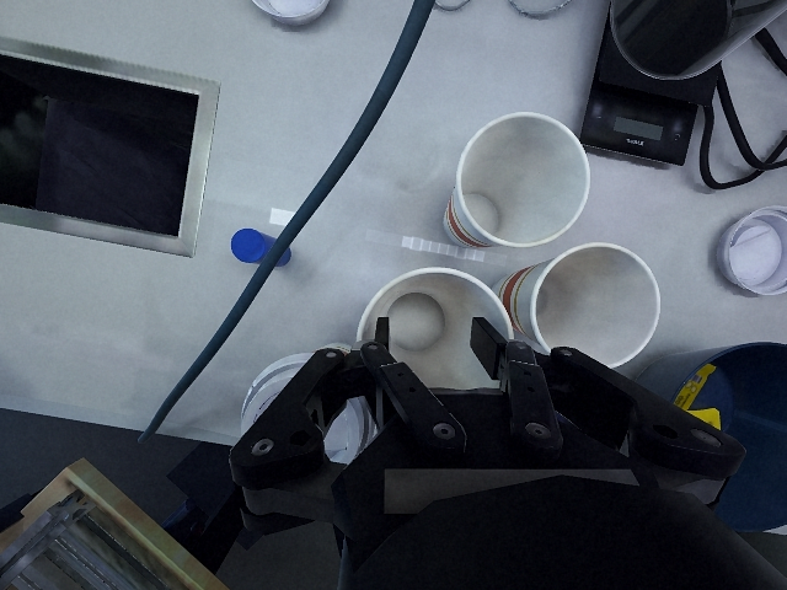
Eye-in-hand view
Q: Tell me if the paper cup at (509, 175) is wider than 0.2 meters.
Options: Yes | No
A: No
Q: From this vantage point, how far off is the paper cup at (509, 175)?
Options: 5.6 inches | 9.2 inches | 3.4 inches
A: 9.2 inches
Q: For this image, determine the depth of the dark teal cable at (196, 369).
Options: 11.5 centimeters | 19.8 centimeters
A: 19.8 centimeters
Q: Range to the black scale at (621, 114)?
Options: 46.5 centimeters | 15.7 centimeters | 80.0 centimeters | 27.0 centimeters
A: 27.0 centimeters
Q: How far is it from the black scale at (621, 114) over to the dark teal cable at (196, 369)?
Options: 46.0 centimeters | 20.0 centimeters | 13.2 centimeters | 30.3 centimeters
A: 46.0 centimeters
